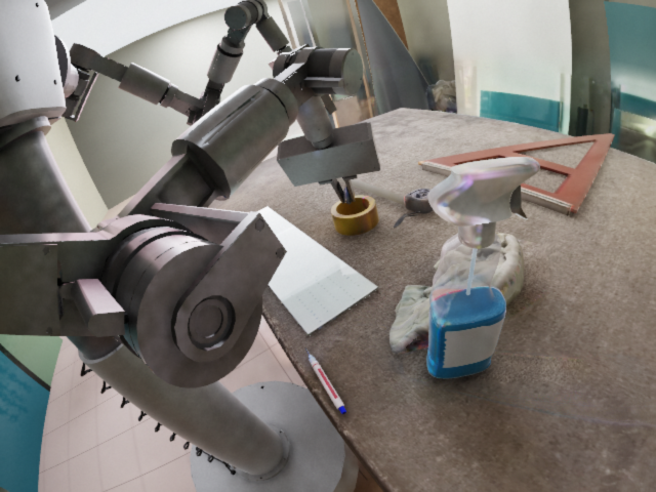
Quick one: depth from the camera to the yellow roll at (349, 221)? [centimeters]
around 62.3 cm
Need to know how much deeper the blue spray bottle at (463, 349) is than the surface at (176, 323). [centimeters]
around 18.2 cm
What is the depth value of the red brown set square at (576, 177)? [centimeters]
around 57.5 cm
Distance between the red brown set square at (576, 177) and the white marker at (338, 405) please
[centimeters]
around 78.4 cm
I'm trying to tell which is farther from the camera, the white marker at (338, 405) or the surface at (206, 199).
the white marker at (338, 405)
